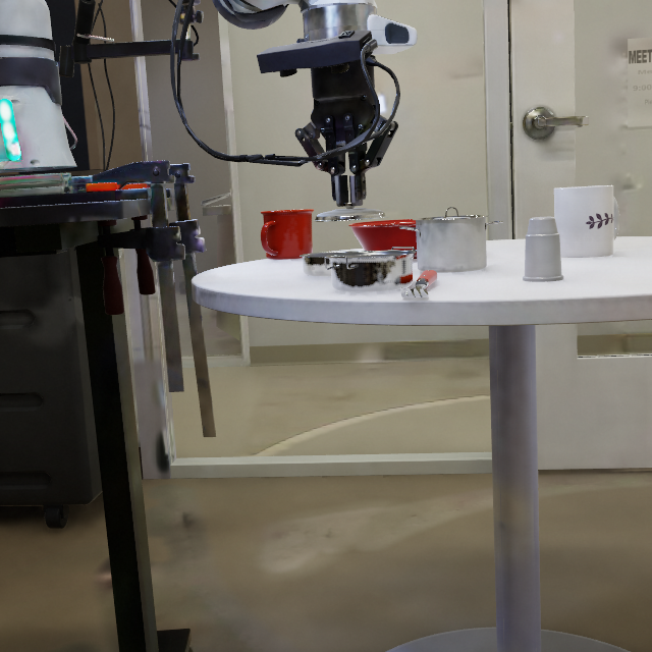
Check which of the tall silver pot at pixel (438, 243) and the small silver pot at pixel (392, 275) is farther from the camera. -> The tall silver pot.
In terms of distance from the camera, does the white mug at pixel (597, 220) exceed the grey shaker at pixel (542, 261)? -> Yes.
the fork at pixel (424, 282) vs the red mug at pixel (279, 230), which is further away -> The red mug.
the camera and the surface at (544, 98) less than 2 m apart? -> No.
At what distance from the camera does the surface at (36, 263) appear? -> Roughly 2.2 m.
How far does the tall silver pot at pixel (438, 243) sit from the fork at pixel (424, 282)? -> Roughly 0.2 m.
